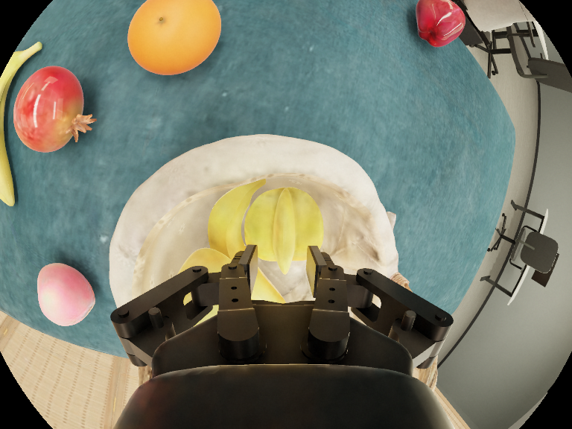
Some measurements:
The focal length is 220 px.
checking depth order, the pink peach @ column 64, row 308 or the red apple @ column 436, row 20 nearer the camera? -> the pink peach
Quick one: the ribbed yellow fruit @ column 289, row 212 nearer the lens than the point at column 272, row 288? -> yep
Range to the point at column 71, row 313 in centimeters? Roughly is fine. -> approx. 13 cm
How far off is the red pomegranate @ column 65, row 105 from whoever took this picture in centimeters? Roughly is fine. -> approx. 9 cm
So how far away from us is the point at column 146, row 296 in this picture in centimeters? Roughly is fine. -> approx. 8 cm
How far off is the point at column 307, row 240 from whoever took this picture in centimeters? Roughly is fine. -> approx. 18 cm
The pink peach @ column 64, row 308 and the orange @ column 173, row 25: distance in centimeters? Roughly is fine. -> approx. 27 cm
